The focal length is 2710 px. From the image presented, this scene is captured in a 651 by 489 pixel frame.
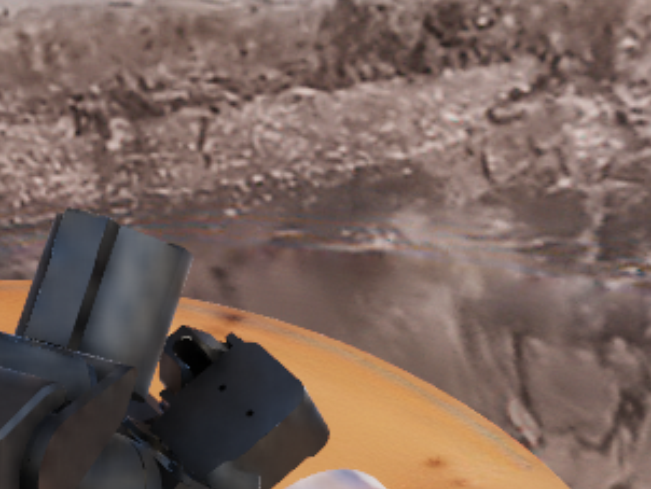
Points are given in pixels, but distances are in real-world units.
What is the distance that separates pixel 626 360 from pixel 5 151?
16.55 inches

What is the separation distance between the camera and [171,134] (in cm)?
161.2

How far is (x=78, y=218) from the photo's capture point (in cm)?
103.8

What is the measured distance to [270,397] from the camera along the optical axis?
1.093 meters

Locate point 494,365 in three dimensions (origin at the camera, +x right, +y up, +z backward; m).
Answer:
(0.108, -0.077, -1.722)

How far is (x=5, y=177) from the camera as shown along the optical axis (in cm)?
161.4

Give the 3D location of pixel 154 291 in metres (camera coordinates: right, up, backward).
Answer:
(-0.066, -0.018, -1.049)

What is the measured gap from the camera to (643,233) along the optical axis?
167.5 cm

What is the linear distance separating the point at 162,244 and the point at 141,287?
19 millimetres

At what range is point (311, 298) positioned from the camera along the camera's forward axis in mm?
1679

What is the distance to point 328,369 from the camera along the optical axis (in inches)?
54.08

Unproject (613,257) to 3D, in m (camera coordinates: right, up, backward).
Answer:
(0.179, -0.008, -1.682)

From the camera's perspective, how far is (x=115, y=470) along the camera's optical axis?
104.6cm

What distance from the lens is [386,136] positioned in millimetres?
1624
